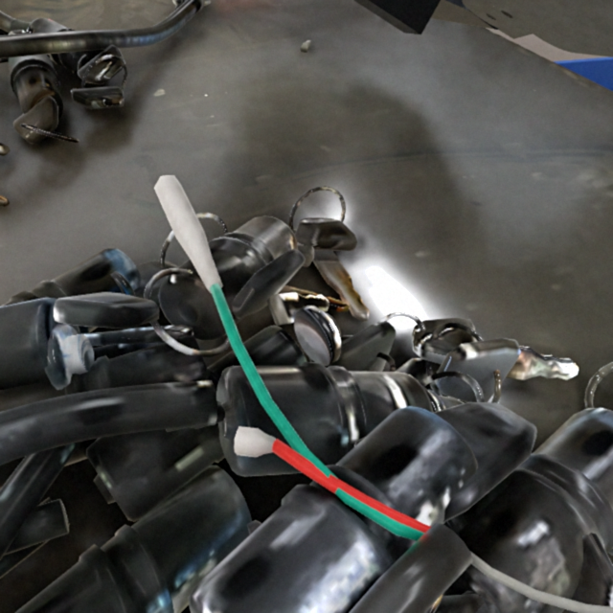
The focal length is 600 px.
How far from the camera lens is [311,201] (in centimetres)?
25.4

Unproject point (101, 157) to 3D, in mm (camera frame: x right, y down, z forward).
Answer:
(-96, -70, 281)

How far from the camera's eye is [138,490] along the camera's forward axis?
13.7 centimetres

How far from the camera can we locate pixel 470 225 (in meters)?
0.242

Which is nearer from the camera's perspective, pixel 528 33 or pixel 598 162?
pixel 528 33

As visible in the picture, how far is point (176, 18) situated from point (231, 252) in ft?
0.875

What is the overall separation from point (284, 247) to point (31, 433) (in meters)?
0.103

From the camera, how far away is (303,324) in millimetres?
162

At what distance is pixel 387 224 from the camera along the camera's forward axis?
243mm

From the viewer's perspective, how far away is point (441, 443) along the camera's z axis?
0.363 ft

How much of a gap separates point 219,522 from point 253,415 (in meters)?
0.026

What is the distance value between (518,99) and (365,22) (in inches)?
5.34

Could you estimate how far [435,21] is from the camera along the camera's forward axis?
403 mm

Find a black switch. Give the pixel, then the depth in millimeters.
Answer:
(56,338), 143 millimeters

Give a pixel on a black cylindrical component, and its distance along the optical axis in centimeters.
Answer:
[407, 576], 8.6 centimeters

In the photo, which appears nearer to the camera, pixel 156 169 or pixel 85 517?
pixel 85 517

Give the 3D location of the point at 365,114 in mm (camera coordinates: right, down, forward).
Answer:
(30, -99, 310)

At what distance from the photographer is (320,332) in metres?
0.157

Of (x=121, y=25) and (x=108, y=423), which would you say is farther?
(x=121, y=25)
